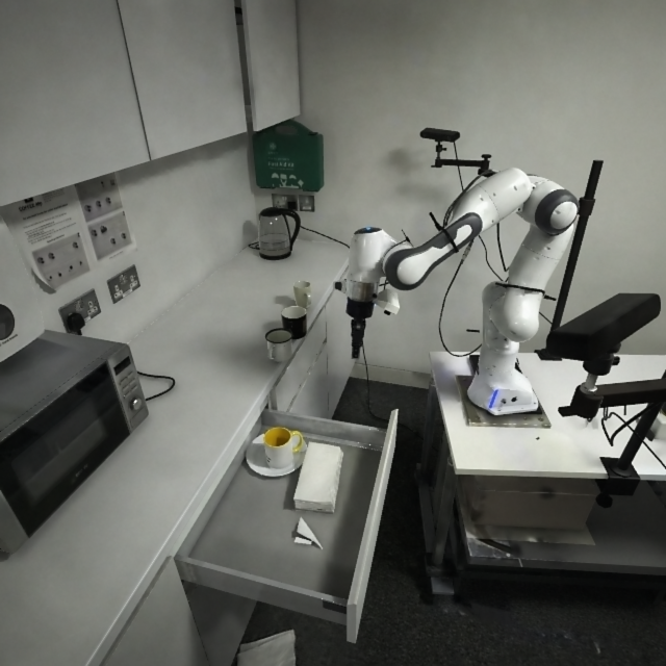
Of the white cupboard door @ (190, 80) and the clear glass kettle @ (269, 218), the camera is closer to the white cupboard door.
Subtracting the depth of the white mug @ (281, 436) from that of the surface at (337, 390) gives 104cm.
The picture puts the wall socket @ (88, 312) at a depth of 140cm.
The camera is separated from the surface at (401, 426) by 249cm.
